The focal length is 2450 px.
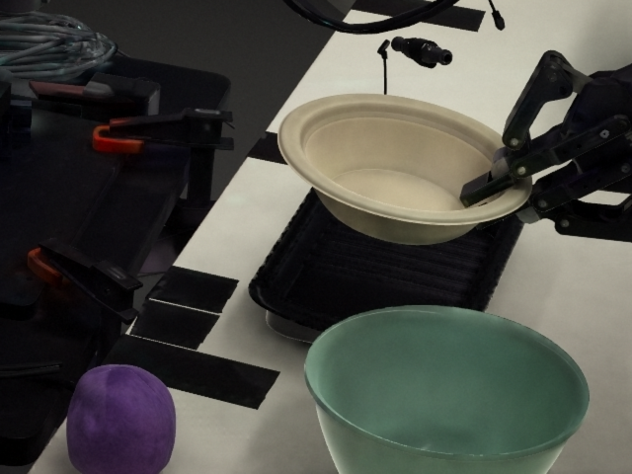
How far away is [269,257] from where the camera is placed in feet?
5.438

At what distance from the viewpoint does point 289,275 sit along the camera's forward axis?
167.9cm

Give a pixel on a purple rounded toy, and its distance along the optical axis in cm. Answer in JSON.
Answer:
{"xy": [105, 410], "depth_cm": 140.9}

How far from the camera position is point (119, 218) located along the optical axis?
72.32 inches

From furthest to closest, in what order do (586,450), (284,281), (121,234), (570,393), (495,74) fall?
1. (495,74)
2. (121,234)
3. (284,281)
4. (586,450)
5. (570,393)

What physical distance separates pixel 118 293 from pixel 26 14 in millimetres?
447

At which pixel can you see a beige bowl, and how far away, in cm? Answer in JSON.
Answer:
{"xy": [353, 170], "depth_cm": 154.1}

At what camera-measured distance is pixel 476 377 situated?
4.924 ft

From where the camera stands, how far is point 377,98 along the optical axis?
5.095 feet

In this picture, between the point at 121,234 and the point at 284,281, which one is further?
the point at 121,234

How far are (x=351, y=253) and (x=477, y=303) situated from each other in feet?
0.453

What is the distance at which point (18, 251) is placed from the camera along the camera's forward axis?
1.749m

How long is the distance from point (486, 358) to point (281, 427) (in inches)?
5.34

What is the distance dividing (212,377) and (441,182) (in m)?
0.193

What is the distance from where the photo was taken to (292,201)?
5.898 feet

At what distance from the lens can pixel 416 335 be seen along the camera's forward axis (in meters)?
1.499

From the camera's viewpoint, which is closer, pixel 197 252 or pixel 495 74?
pixel 197 252

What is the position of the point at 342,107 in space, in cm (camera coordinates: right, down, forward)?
(1.6, -8.1, 153.7)

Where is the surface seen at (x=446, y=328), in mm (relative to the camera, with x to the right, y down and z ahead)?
(80, 56, 1499)
